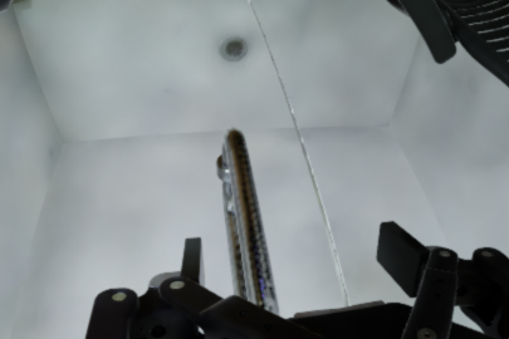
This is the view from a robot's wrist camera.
How far ahead of your fingertips is pixel <259, 255>, counting only the way the gripper faces?
[A] 1.8 inches
[B] 2.7 inches
A
Report pixel <259, 255>'s offset above or below the gripper's aim line in the tool frame.
[A] down: 1.3 inches
[B] up: 1.3 inches
A
